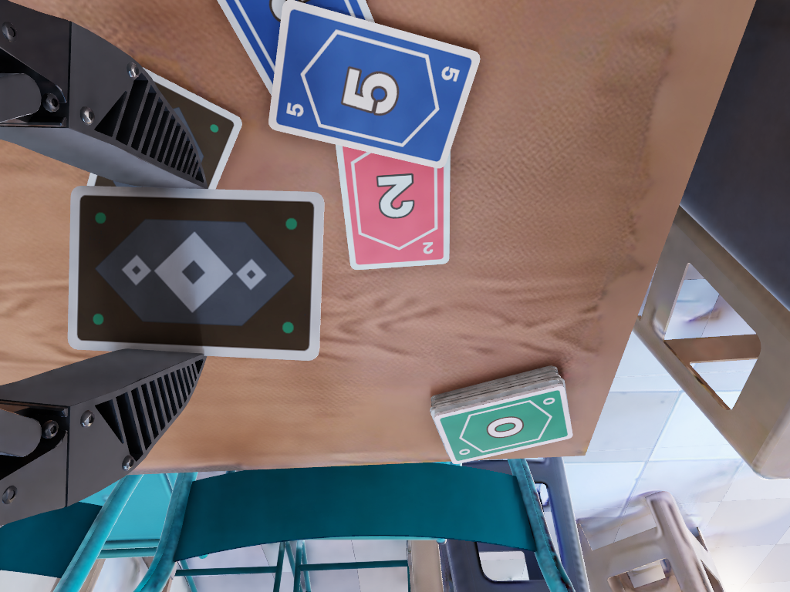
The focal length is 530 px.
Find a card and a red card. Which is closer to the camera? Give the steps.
Card: at (255, 298), depth ~ 17.0 cm
Red card: at (413, 228), depth ~ 27.5 cm
Compare the depths: 17.0 < 27.5
Closer to the camera: card
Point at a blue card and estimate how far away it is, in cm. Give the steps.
Location: (356, 78)
Endpoints: (275, 62), (462, 114)
Size in the image = sqrt((462 - 275)**2 + (114 - 62)**2) = 194 px
True size ~ 8.4 cm
Depth = focal length * true size / size in the image = 530 * 8.4 / 194 = 22.9 cm
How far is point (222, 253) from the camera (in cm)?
17.0
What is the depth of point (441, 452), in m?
0.391
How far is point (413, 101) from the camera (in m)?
0.235
